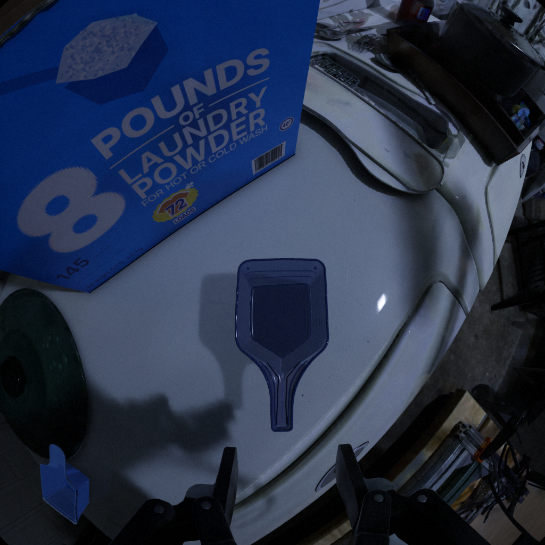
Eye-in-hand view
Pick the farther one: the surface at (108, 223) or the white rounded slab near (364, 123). white rounded slab near (364, 123)
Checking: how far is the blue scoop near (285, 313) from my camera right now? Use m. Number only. 0.245
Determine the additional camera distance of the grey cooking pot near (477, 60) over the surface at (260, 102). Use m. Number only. 0.067
